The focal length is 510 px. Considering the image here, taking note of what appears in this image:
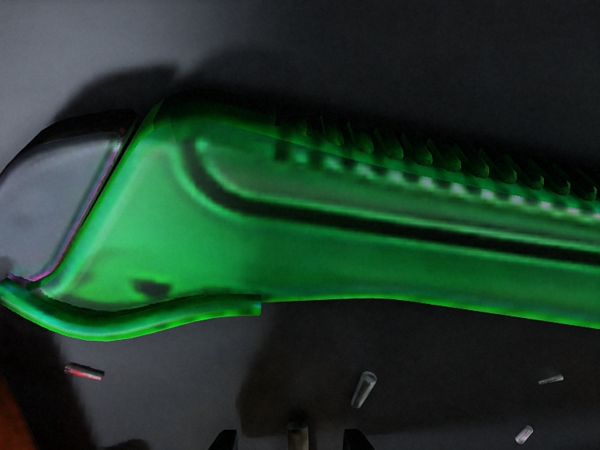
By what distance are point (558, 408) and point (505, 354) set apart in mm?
23

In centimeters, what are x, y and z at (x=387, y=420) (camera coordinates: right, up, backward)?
(1.9, -4.2, -11.1)

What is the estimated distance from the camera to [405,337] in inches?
3.84

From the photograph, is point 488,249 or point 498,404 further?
point 498,404

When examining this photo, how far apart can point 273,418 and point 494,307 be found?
0.056m

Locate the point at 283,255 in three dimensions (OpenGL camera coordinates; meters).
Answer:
(-0.002, -0.004, -0.070)

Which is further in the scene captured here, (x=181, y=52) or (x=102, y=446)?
(x=102, y=446)

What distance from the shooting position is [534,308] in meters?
0.077

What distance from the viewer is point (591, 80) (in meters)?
0.072

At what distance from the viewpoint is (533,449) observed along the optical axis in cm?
11.9

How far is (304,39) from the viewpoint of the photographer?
6.8 cm

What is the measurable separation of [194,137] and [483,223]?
39mm

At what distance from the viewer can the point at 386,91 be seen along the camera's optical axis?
0.235 feet

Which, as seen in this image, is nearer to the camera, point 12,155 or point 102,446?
point 12,155

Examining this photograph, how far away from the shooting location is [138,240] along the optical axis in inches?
2.65

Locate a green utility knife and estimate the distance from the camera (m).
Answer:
[255,196], 0.064 m

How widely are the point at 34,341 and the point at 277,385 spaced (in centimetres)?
4.7

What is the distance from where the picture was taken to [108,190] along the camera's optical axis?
64 mm
